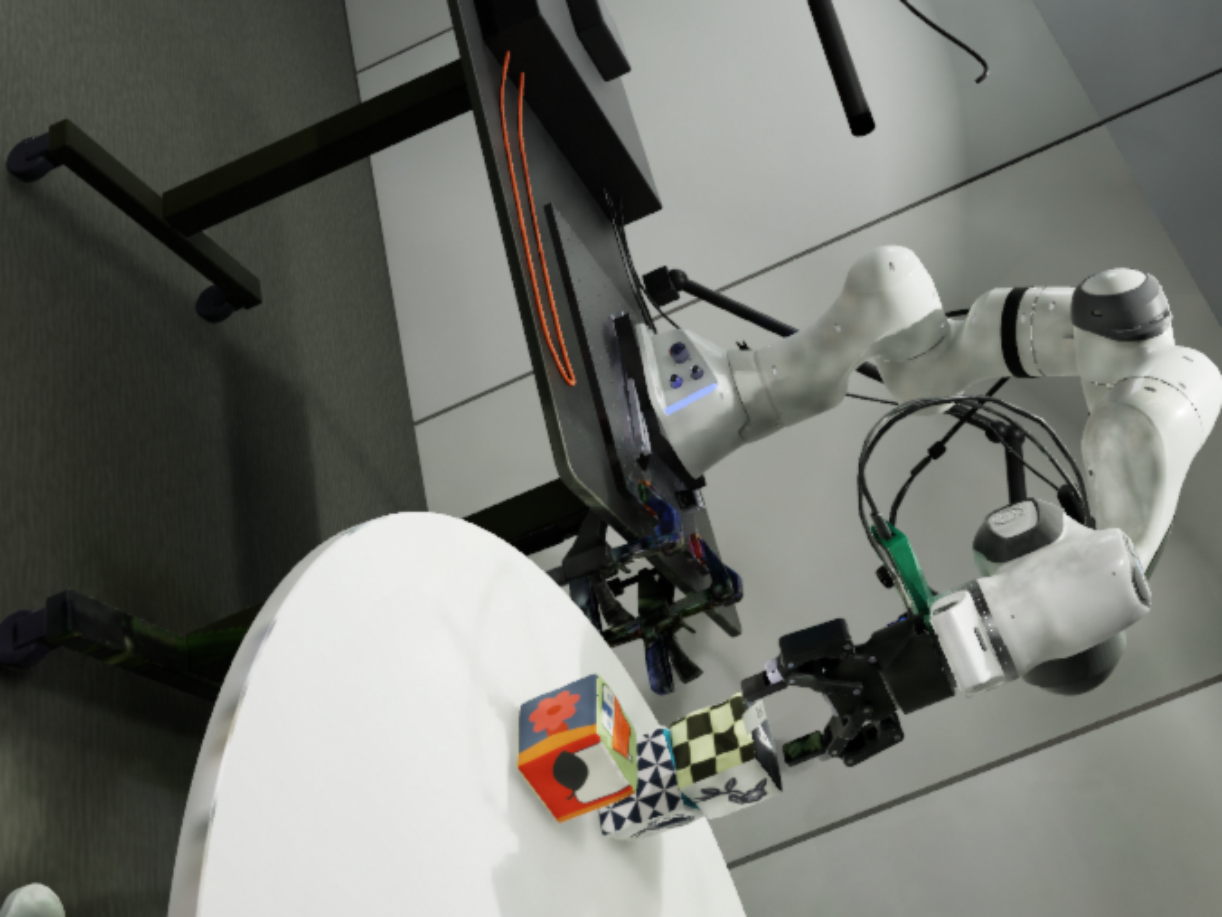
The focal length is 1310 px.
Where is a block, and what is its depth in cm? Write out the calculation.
Location: (727, 747)
Opposite edges: (707, 707), (741, 808)
Size in the image = sqrt((741 - 707)^2 + (808 - 707)^2) = 107 px
Actual size: about 10.1 cm
Distance from the camera = focal length * actual size / size in the image = 1310 * 10.1 / 107 = 123.7 cm
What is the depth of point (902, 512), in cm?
263.8
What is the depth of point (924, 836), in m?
2.345
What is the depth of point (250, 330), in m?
2.531
